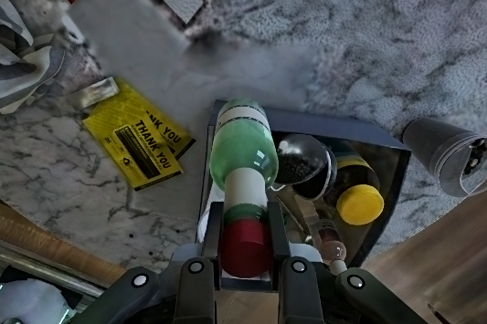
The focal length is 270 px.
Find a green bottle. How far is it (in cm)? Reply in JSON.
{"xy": [238, 151], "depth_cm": 17.1}
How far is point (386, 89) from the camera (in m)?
0.43
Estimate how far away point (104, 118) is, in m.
0.44
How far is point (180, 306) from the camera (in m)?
0.08
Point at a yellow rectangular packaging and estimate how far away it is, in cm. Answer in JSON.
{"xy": [139, 139], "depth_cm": 46.3}
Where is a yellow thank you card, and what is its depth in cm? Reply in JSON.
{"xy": [169, 131], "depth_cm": 45.9}
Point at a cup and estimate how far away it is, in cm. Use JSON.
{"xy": [485, 176], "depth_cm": 39.0}
